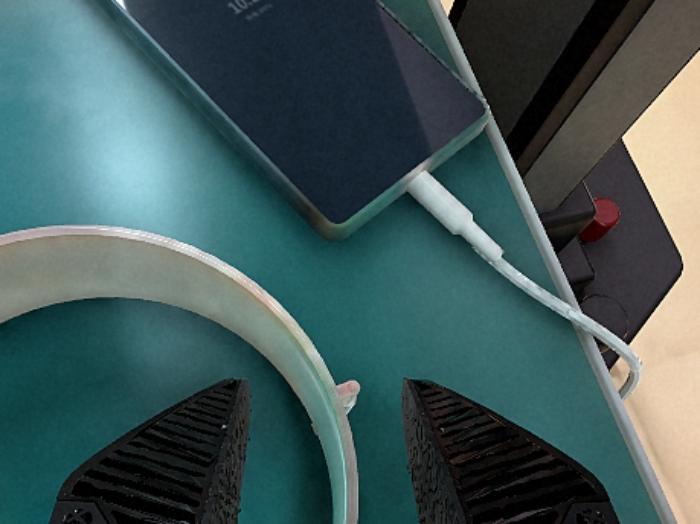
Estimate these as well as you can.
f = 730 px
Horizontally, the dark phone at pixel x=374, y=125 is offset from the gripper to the right.
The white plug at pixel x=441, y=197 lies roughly 8.8 centimeters from the fingertips.
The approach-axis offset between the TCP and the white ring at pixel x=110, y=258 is 2.6 centimeters.
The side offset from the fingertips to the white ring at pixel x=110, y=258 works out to 5.3 centimeters to the left.
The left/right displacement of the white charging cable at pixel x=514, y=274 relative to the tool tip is 6.0 centimeters to the right.
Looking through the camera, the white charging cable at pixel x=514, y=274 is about 22.6 centimeters away.
